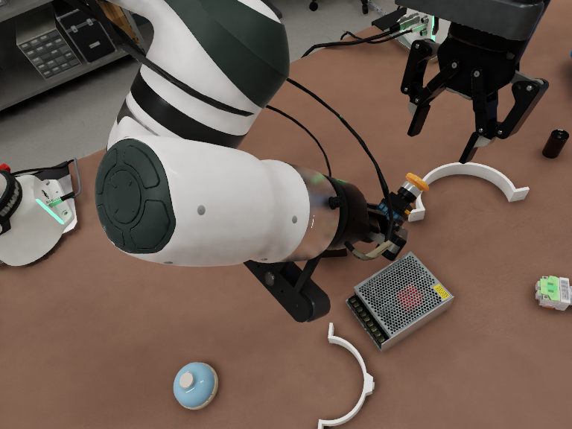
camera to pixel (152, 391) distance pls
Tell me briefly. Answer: It's about 587 mm away.
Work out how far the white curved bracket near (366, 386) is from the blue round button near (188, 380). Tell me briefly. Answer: I'd say 250 mm.
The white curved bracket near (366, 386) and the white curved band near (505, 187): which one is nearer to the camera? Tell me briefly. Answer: the white curved bracket
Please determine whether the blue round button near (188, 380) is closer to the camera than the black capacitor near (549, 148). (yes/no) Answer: yes
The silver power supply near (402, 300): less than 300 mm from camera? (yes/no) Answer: no
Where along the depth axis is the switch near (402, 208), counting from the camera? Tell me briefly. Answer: Close to 488 mm.
